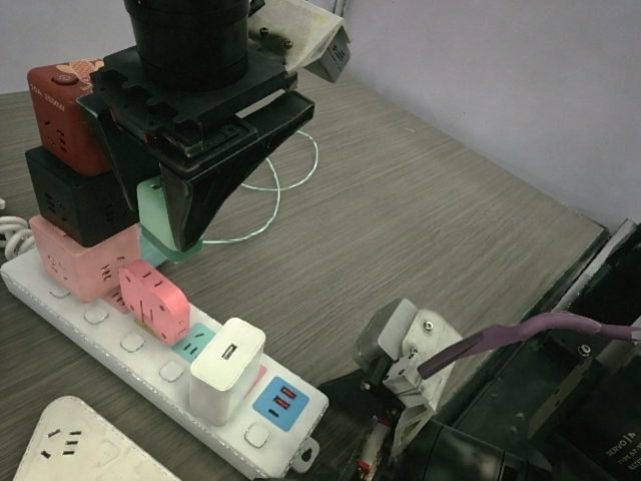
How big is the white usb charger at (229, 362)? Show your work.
Actual span ≈ 7.6 cm
Endpoints: (195, 414), (253, 326)
Span in the image = √((253 − 195)² + (414 − 326)²) = 105 px
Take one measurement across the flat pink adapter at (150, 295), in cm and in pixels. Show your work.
Actual span ≈ 7.3 cm
Endpoints: (122, 267), (188, 333)
Span in the image = √((188 − 122)² + (333 − 267)²) = 93 px
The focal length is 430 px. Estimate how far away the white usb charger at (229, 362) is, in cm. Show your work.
Depth = focal length × actual span / span in the image = 430 × 7.6 / 105 = 31.1 cm
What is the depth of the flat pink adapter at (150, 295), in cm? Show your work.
Depth = focal length × actual span / span in the image = 430 × 7.3 / 93 = 33.8 cm
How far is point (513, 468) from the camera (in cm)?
23.8
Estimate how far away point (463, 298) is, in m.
0.51
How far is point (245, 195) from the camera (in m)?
0.56
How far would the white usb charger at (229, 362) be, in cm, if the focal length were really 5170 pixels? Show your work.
Depth = focal length × actual span / span in the image = 5170 × 7.6 / 105 = 374.2 cm
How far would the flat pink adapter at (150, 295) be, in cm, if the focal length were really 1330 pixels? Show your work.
Depth = focal length × actual span / span in the image = 1330 × 7.3 / 93 = 104.4 cm
